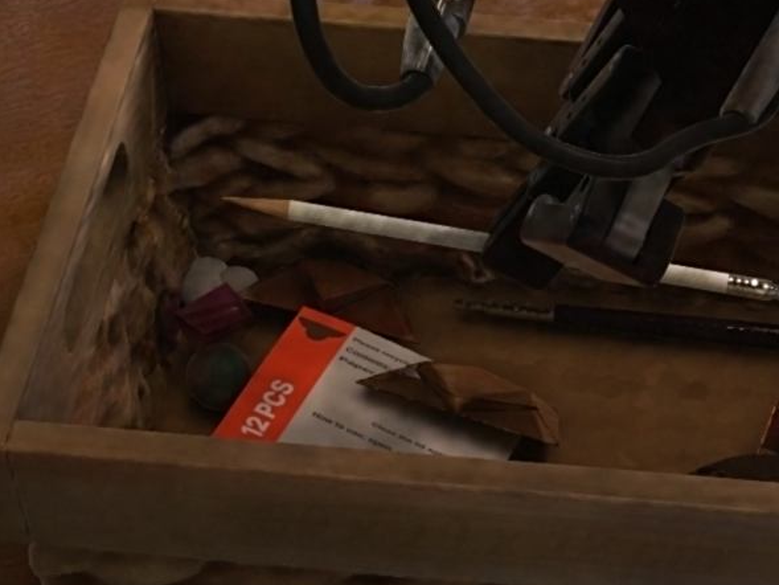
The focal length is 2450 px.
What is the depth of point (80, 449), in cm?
66.6
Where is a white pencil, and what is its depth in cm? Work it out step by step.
Location: (273, 205)
Edges: (222, 198), (485, 242)
Span in pixels = √((485 − 222)² + (242 − 198)²) = 267 px
True span ≈ 8.0 cm
Distance from the camera = focal length × true span / span in pixels = 2450 × 8.0 / 267 = 73.4 cm
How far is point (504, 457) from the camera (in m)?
0.803
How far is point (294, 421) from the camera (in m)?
0.801
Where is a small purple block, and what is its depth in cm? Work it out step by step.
Location: (200, 324)
Edges: (188, 341), (244, 303)
Span in pixels = √((244 − 188)² + (341 − 303)²) = 68 px
True span ≈ 2.3 cm
Distance from the camera = focal length × true span / span in pixels = 2450 × 2.3 / 68 = 82.9 cm
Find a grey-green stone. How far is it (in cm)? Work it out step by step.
Location: (217, 389)
Edges: (198, 400), (236, 346)
Span in pixels = √((236 − 198)² + (400 − 346)²) = 66 px
True span ≈ 2.2 cm
Distance from the camera = focal length × true span / span in pixels = 2450 × 2.2 / 66 = 81.7 cm
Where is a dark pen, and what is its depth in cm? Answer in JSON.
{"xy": [708, 332], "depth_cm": 83.6}
